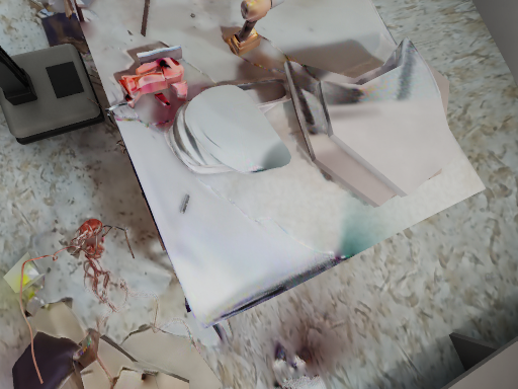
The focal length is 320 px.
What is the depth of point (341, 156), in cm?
116.0
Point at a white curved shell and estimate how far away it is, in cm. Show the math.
Position in the image: (216, 130)
Edge pixels: (202, 92), (265, 171)
Size in the image = √((265 − 202)² + (171 − 92)²) = 101 px
True size ≈ 34.1 cm
Distance = focal length × true size ÷ size in the image = 320 × 34.1 ÷ 101 = 108.0 cm
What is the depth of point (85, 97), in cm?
186.3
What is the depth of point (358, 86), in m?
1.182
